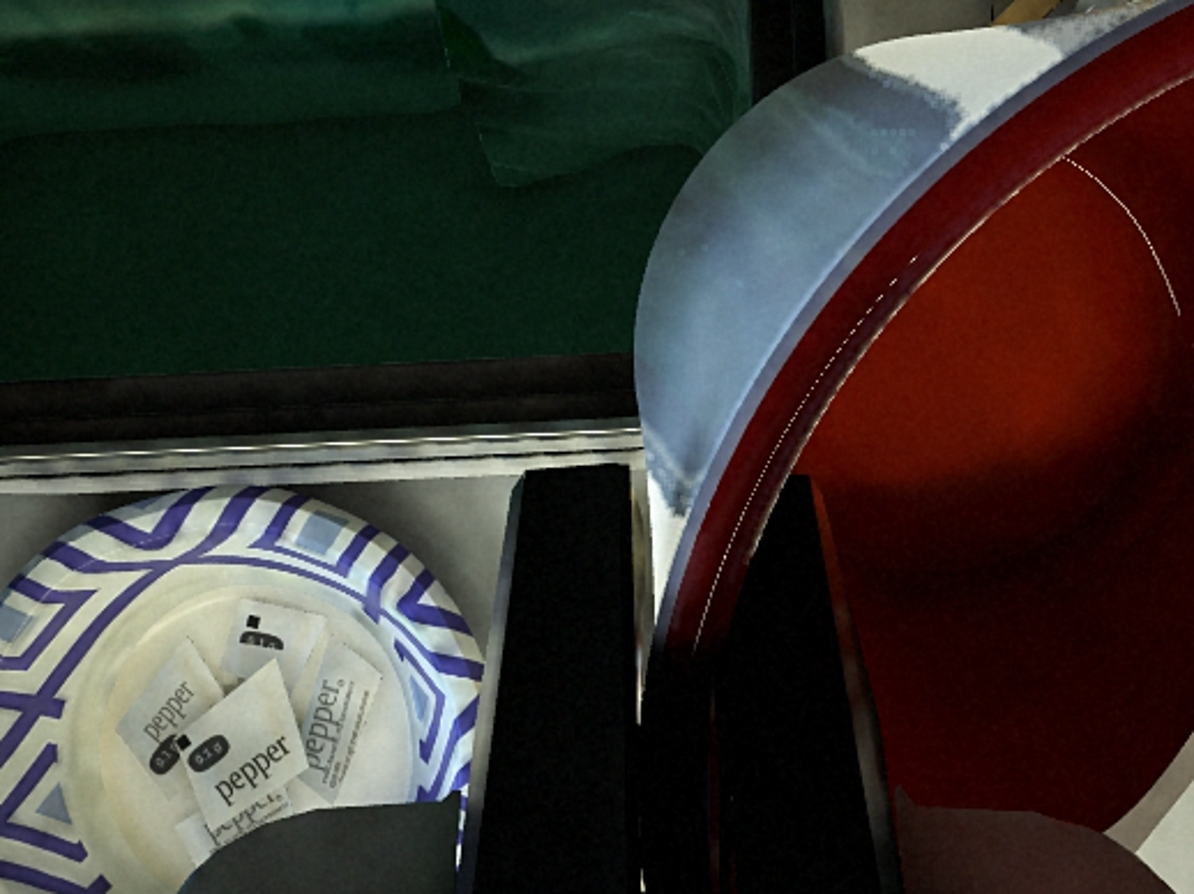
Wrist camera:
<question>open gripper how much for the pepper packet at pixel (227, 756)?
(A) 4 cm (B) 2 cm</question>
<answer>A</answer>
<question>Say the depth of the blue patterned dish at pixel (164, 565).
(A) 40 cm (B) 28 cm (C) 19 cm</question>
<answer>A</answer>
